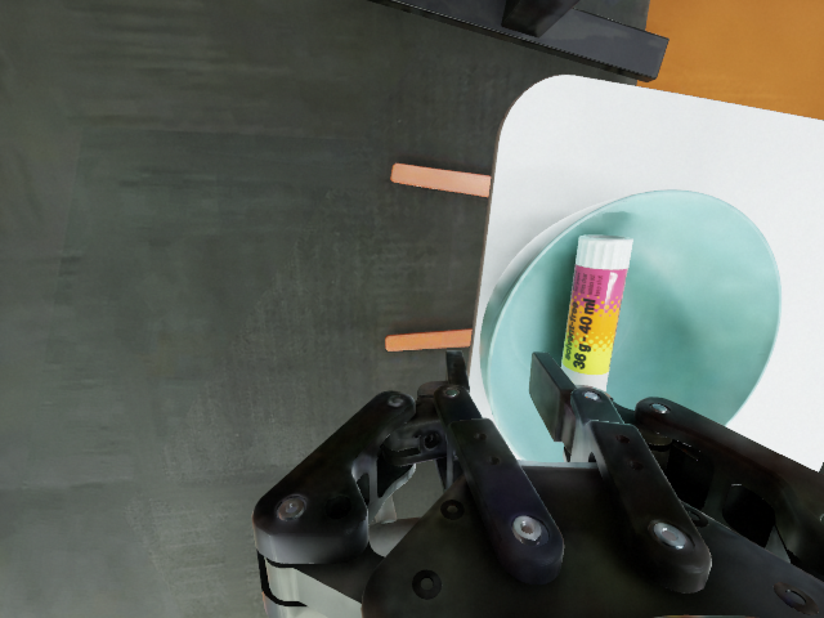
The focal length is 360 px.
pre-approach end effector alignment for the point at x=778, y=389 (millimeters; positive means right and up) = +268, -78
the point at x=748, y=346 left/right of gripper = right
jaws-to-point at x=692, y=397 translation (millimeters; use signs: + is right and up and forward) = +144, -49, +65
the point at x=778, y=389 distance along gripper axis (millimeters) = 134
